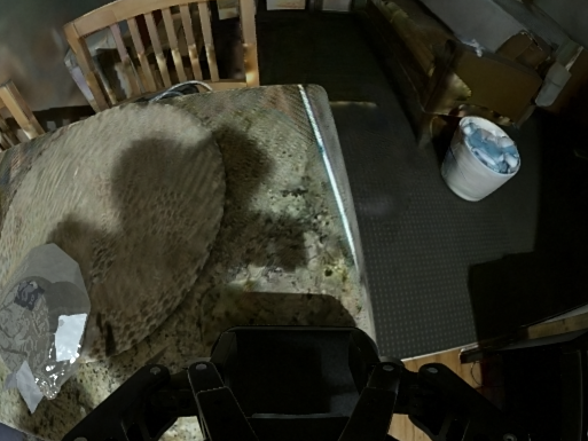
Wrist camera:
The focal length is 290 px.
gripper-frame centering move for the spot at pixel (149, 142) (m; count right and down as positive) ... [-0.19, -0.17]
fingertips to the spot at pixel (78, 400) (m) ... 0.27
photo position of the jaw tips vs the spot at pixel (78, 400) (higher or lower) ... higher
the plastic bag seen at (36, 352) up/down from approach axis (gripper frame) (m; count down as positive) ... 0.06
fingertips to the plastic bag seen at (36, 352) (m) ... 0.29
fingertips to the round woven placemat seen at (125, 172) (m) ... 0.30
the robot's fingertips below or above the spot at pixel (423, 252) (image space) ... below
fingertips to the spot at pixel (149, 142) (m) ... 0.32
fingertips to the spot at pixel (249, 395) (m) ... 0.07
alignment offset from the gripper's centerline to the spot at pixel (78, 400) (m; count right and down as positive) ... [-0.23, 0.12]
